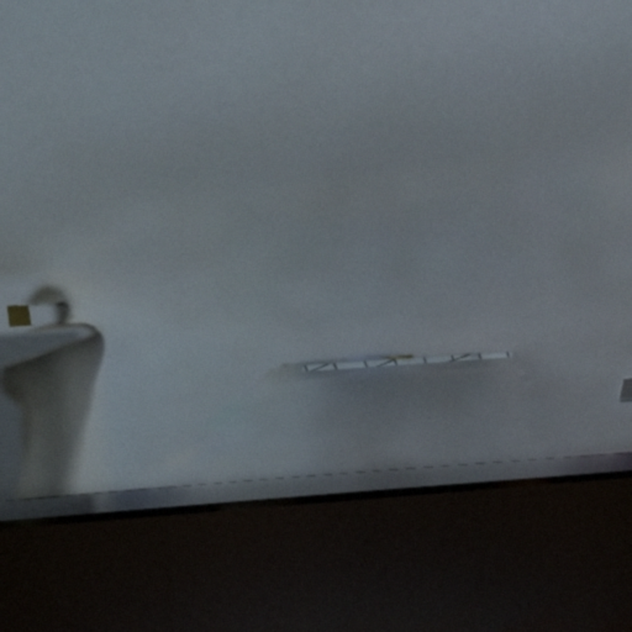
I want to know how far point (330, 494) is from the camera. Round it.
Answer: 437 centimeters.
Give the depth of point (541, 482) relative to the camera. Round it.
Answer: 445 centimeters.
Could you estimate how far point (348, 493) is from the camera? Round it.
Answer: 438 centimeters.
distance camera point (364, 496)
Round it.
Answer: 437 centimeters.
